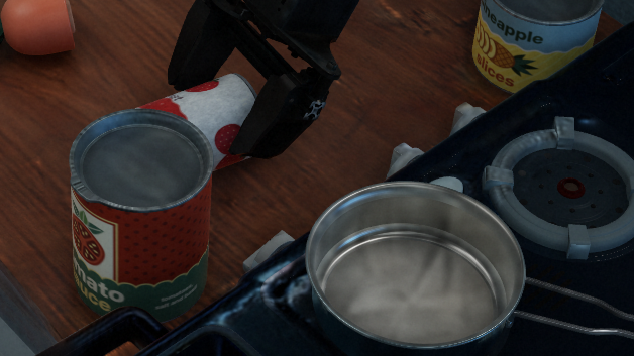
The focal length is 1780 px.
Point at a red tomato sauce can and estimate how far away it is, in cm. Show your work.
Location: (135, 253)
Endpoints: (71, 211), (209, 219)
Apparent size = sqrt((209 - 71)**2 + (219 - 211)**2) = 138 px
Real size ~ 6.4 cm
Depth = focal length * real size / apparent size = 1780 * 6.4 / 138 = 82.6 cm
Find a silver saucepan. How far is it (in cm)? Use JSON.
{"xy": [463, 254], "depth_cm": 82.8}
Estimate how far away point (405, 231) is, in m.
0.834
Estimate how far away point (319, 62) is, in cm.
86.8
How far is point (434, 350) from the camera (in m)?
0.759
